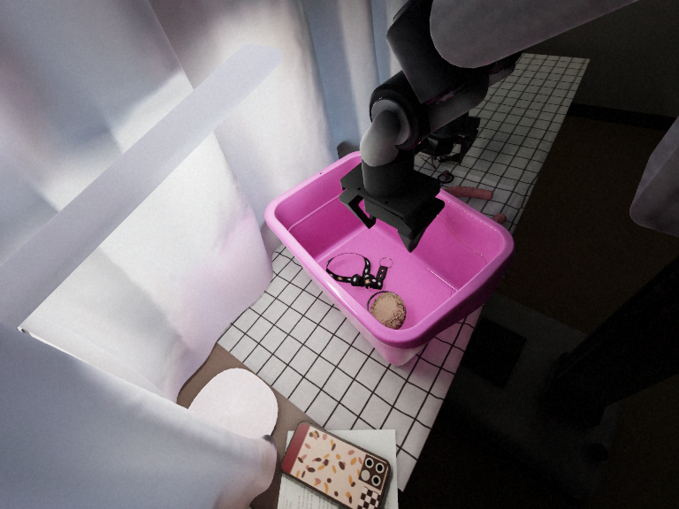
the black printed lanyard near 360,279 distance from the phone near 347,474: 33.7cm
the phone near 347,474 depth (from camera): 45.9cm
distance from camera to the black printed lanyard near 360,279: 66.6cm
